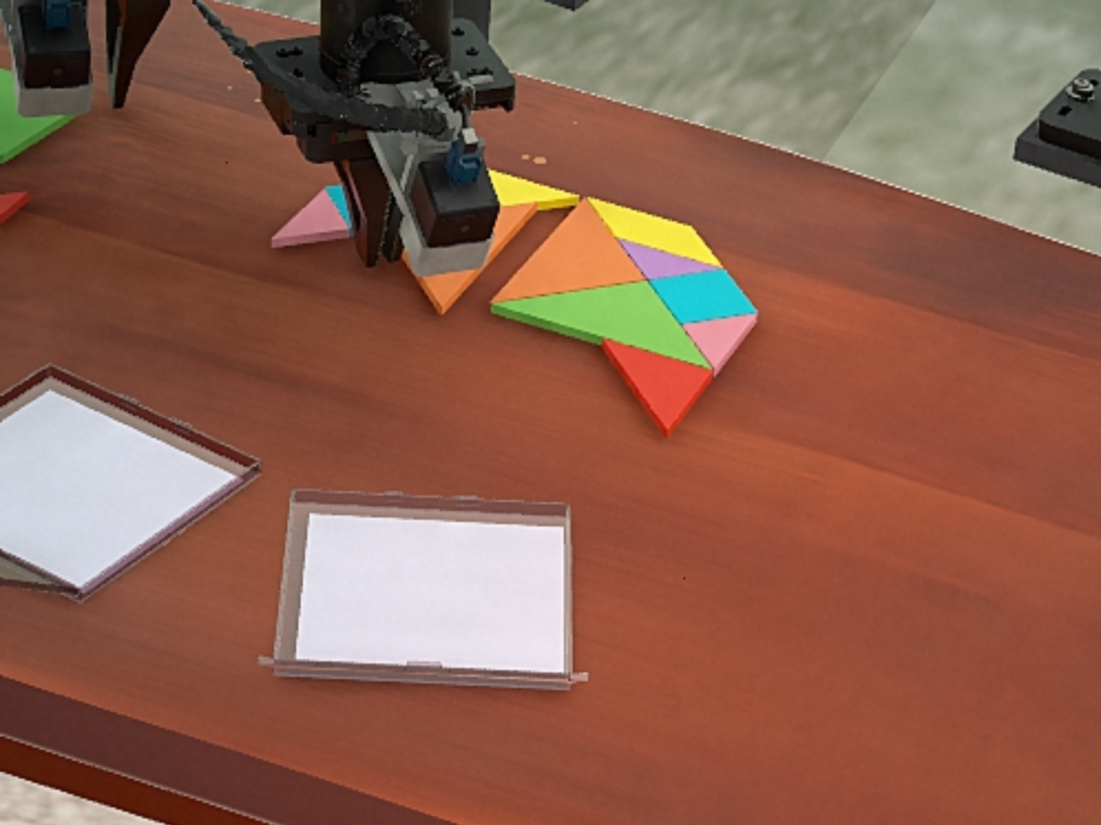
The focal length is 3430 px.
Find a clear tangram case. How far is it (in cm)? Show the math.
Position in the image: (487, 569)
Opposite edges: (281, 581), (572, 595)
Span in pixels = sqrt((572 - 281)^2 + (595 - 581)^2) = 291 px
Actual span: about 11.5 cm
Depth = focal length * actual span / span in pixels = 3430 * 11.5 / 291 = 135.5 cm
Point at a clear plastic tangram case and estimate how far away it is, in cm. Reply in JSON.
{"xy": [93, 454], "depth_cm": 141.5}
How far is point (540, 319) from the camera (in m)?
1.525
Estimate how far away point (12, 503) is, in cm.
138.2
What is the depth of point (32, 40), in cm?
150.0
